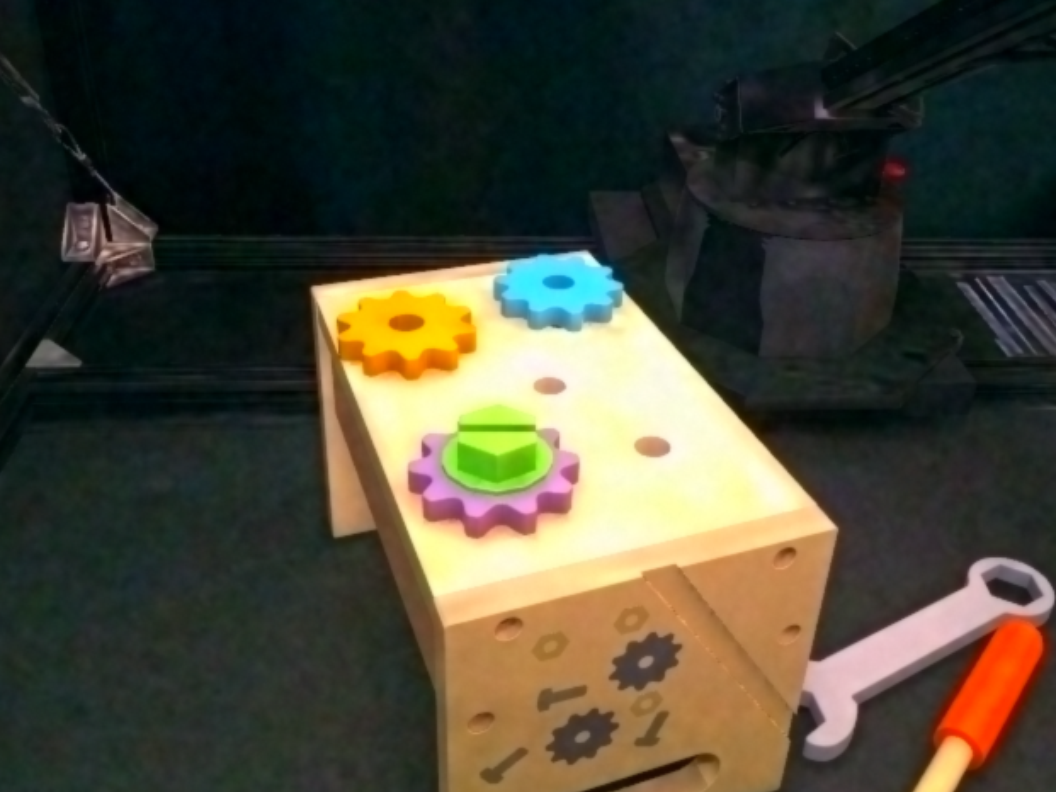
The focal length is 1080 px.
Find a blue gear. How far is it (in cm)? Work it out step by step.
Location: (563, 284)
Edges: (493, 293), (621, 293)
Size in the image = 621 - 493 = 128 px
Real size: about 5.3 cm
Distance from the camera = focal length * real size / size in the image = 1080 * 5.3 / 128 = 44.7 cm
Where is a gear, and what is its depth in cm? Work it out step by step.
Location: (381, 344)
Edges: (338, 335), (475, 335)
Size in the image = 475 - 338 = 137 px
Real size: about 5.1 cm
Distance from the camera = focal length * real size / size in the image = 1080 * 5.1 / 137 = 40.2 cm
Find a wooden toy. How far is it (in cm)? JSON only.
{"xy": [531, 678], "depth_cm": 31.5}
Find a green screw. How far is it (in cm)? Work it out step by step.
Location: (507, 463)
Edges: (444, 450), (550, 450)
Size in the image = 550 - 444 = 106 px
Real size: about 3.4 cm
Distance from the camera = focal length * real size / size in the image = 1080 * 3.4 / 106 = 34.6 cm
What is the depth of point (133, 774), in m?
0.393
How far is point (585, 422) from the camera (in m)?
0.377
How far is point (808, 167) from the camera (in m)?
0.589
